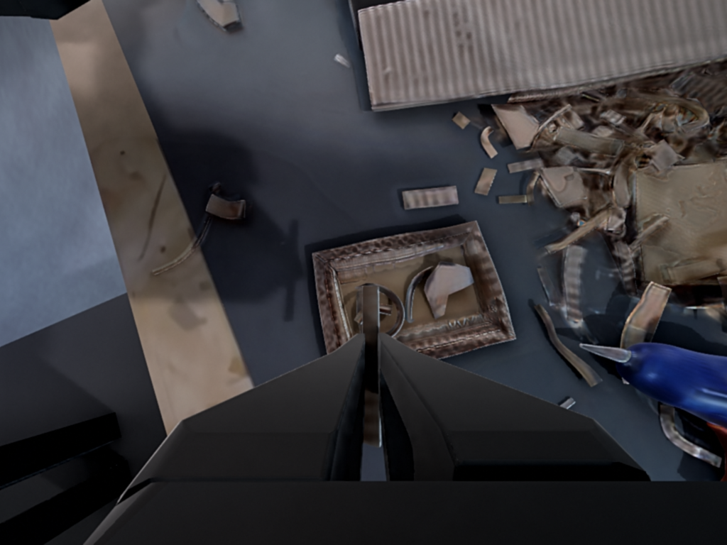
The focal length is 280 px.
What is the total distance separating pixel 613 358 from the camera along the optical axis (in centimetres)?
14.1

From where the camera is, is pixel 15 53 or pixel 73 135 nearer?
pixel 73 135

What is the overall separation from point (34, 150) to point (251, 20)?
4.437ft

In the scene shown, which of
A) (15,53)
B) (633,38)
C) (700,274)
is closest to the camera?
(700,274)

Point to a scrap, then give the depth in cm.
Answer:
(217, 206), 16.5 cm

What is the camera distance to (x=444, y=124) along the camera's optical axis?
18.6 centimetres

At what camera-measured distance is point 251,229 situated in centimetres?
17.0

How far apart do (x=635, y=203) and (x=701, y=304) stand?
66 mm

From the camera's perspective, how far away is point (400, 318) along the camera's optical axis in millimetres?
143

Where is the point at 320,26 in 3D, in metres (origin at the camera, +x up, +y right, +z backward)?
(0.181, -0.032, -0.206)

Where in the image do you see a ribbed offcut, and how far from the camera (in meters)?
(435, 195), 0.171 meters

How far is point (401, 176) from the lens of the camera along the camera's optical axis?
17.8 cm

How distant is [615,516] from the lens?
23 millimetres

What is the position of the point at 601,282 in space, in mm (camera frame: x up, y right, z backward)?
(-6, 137, -162)

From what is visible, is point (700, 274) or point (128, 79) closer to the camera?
point (700, 274)

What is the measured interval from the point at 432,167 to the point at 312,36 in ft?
0.44

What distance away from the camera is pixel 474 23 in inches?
7.20

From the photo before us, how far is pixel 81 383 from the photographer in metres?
0.57

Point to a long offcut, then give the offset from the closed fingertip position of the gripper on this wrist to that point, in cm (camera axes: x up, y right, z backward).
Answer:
(587, 375), offset (-2.4, 11.3, -3.9)

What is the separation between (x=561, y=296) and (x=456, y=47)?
0.554ft
